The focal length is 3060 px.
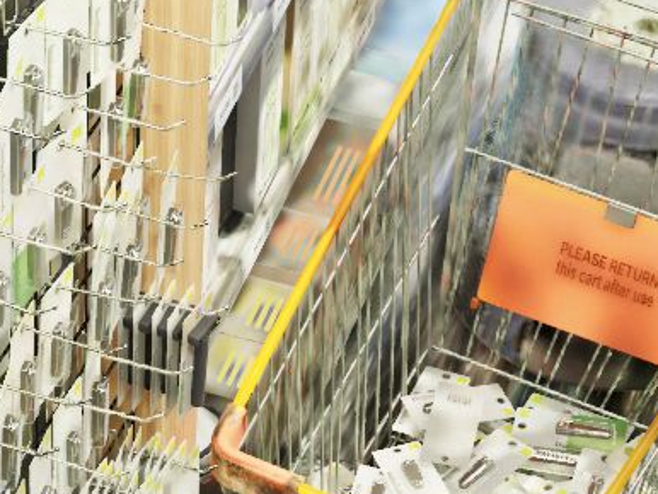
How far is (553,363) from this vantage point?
4.005 meters

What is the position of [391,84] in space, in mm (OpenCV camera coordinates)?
(81, -211, 3980)

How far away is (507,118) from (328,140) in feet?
0.864

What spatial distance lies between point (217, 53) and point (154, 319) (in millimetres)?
620

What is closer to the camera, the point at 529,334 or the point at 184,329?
the point at 184,329

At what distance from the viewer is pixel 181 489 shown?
2728mm

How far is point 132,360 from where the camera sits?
8.723 feet

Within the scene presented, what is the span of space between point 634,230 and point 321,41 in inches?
20.61

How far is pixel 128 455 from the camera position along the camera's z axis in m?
2.757

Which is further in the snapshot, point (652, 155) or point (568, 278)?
point (652, 155)

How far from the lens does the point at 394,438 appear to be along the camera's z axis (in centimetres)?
334.0

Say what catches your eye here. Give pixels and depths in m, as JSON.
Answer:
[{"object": "wire shopping cart", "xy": [655, 271], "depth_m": 3.272}]

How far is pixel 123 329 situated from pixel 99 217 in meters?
0.180

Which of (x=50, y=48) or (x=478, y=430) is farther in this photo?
(x=478, y=430)

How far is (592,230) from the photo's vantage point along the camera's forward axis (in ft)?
10.783

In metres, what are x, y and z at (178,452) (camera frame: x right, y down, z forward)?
(-0.135, 0.183, 2.727)

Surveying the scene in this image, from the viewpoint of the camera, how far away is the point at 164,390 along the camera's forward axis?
2671mm

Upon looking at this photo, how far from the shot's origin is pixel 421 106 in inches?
125.89
